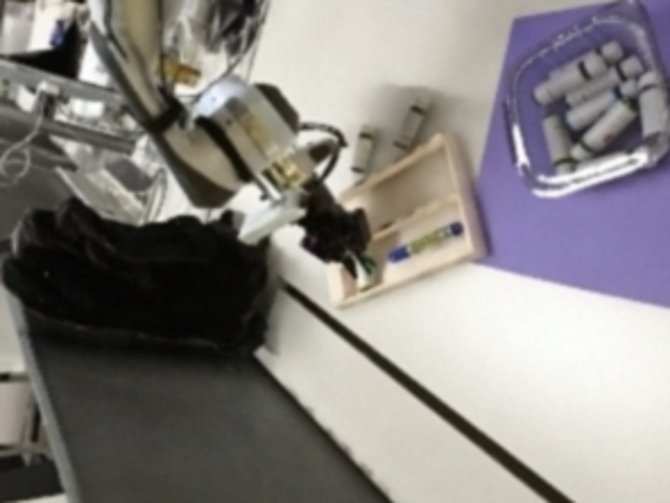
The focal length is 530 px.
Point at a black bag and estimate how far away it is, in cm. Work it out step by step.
Position in the image: (157, 286)
Edge pixels: (2, 239), (262, 289)
Apparent size = sqrt((262 - 2)**2 + (289 - 239)**2) = 265 px
True size ~ 47.7 cm
Distance = focal length * true size / apparent size = 530 * 47.7 / 265 = 95.4 cm
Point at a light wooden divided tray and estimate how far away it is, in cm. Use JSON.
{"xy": [404, 191], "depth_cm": 82.1}
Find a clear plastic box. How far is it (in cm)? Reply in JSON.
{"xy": [625, 105], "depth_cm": 52.2}
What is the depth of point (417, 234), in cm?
79.0
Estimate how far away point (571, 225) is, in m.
0.615
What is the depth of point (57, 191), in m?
1.830
